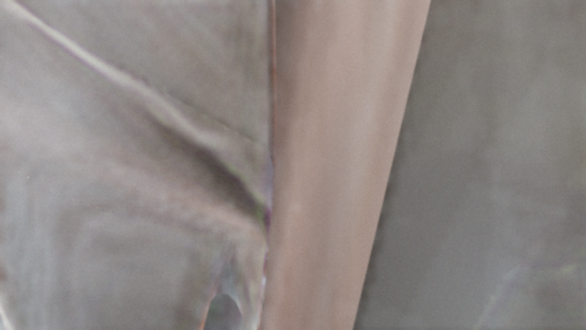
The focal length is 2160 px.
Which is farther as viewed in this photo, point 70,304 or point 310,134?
point 310,134

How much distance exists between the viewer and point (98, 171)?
1.833 feet

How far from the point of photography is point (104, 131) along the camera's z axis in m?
0.536

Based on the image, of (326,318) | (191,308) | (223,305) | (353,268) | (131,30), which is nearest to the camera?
(131,30)

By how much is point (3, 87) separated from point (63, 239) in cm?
5.9

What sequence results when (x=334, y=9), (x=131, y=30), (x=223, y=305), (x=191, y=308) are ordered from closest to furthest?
1. (x=131, y=30)
2. (x=191, y=308)
3. (x=223, y=305)
4. (x=334, y=9)

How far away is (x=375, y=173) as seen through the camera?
3.875 feet

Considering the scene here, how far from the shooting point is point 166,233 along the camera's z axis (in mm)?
578

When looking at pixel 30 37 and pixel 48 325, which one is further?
pixel 48 325

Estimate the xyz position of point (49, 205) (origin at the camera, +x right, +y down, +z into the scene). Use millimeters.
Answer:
(-65, 11, 577)

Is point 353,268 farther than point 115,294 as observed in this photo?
Yes

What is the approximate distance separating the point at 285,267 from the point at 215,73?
326 millimetres

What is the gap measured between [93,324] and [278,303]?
0.256 meters

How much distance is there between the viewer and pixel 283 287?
2.790 ft

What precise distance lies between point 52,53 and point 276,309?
1.107 ft

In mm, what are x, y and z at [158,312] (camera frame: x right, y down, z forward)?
(-37, 40, 594)

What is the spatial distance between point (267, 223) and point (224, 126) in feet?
0.110

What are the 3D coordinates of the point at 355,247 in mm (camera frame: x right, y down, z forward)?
(33, 44, 1147)

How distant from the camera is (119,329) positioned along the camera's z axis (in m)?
0.597

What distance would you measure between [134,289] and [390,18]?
1.689 feet

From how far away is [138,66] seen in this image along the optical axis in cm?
52.0

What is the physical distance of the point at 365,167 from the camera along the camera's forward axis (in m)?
1.113

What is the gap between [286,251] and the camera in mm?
835
